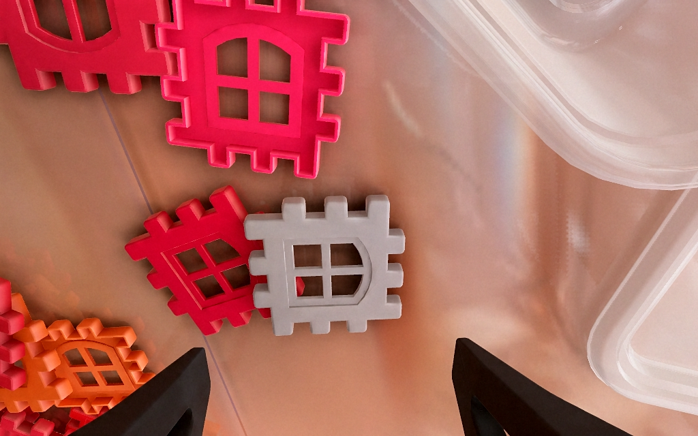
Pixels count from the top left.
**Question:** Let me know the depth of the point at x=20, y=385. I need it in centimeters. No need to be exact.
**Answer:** It's roughly 17 cm from the lens.

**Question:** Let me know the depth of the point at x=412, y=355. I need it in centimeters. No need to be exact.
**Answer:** It's roughly 17 cm from the lens.

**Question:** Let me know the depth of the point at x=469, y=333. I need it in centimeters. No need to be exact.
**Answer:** It's roughly 17 cm from the lens.

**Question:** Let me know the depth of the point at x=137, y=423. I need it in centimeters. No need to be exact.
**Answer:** It's roughly 7 cm from the lens.

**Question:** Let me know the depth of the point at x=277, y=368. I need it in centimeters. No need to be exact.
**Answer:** It's roughly 18 cm from the lens.

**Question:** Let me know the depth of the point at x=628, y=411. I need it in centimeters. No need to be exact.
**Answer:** It's roughly 18 cm from the lens.

